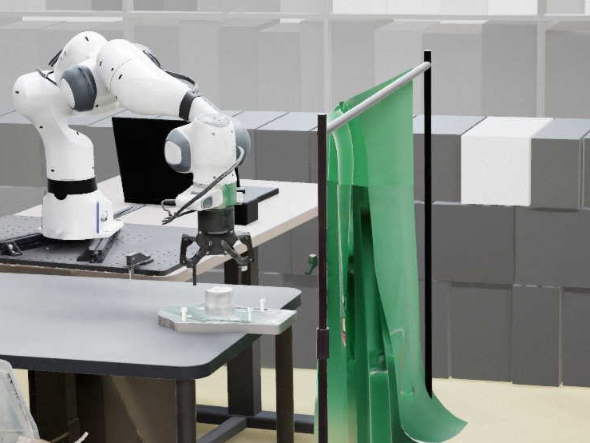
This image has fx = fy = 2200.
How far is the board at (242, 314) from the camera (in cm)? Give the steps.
Actual size: about 28.5 cm
Edge pixels: (158, 313), (296, 316)
Size in the image = sqrt((296 - 158)^2 + (316 - 313)^2) = 138 px
Depth = focal length * actual size / size in the image = 2200 * 28.5 / 138 = 454.3 cm
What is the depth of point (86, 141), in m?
5.11
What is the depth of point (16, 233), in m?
5.38
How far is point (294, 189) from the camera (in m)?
5.94
